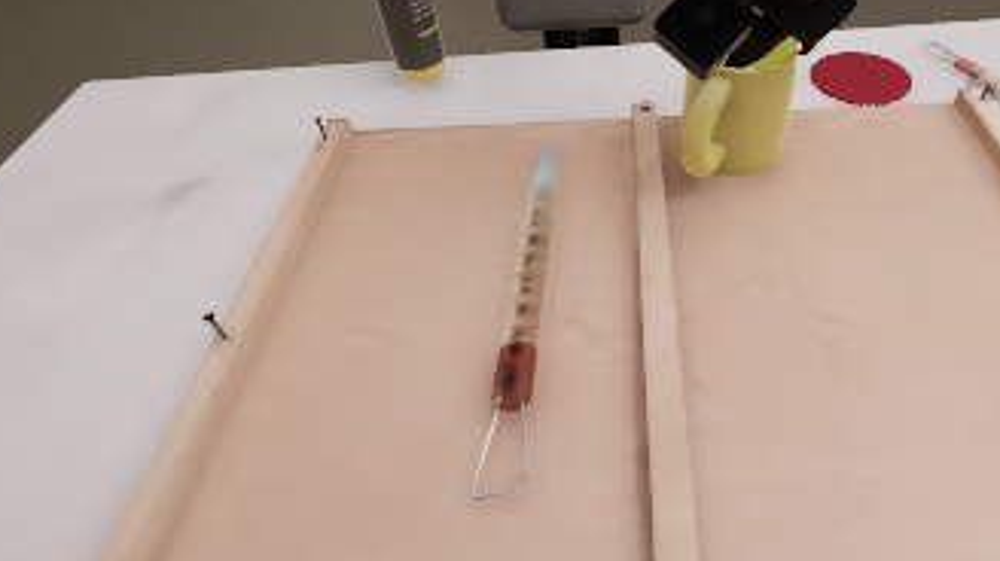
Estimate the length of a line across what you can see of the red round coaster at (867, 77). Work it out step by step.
Real size: about 8.7 cm
Edges: (811, 79), (910, 79)
Size in pixels = 910 - 811 = 99 px
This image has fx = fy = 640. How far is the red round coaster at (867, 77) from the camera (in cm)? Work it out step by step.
Depth = focal length * real size / size in pixels = 640 * 8.7 / 99 = 56.2 cm
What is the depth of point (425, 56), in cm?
61.1
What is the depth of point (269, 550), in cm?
32.1
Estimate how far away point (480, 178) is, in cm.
51.8
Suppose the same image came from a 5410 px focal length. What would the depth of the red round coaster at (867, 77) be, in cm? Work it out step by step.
Depth = focal length * real size / size in pixels = 5410 * 8.7 / 99 = 475.4 cm
